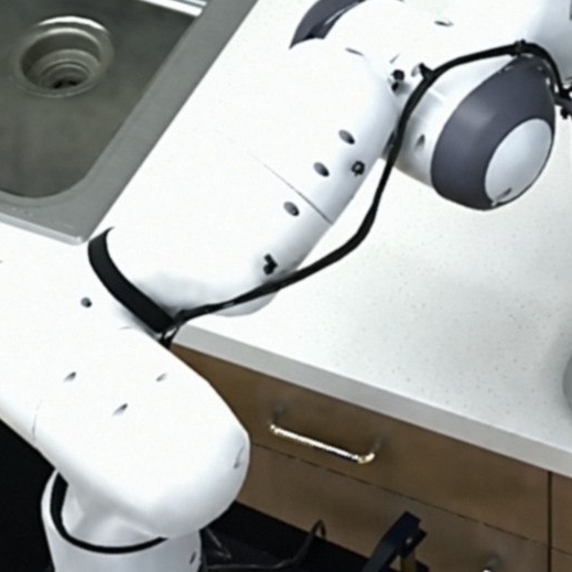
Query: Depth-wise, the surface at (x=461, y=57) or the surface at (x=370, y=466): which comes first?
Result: The surface at (x=461, y=57).
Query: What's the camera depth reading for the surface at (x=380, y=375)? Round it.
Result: 232 centimetres.
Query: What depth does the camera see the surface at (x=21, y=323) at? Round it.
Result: 182 centimetres.
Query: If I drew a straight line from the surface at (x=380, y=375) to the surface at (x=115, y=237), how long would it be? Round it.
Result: 55 centimetres.
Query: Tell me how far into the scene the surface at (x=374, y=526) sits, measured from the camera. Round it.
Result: 255 centimetres.
